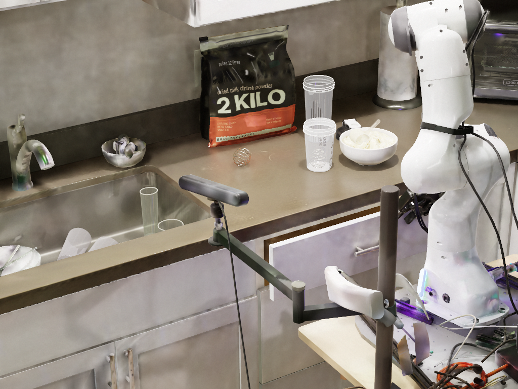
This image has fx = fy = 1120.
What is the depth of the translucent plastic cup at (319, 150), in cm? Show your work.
Actual size ≈ 15.4 cm
Endpoints: (319, 117), (319, 171)
Size in pixels = 171 − 117 = 54 px
Distance = focal length × actual size ÷ size in pixels = 1120 × 15.4 ÷ 54 = 319.4 cm
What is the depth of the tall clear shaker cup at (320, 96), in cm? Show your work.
Actual size ≈ 7.9 cm
Endpoints: (305, 97), (332, 96)
Size in pixels = √((332 − 305)² + (97 − 96)²) = 27 px
Distance = focal length × actual size ÷ size in pixels = 1120 × 7.9 ÷ 27 = 327.7 cm
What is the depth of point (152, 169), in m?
3.21
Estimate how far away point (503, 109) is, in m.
3.56
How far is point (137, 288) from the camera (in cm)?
274.4
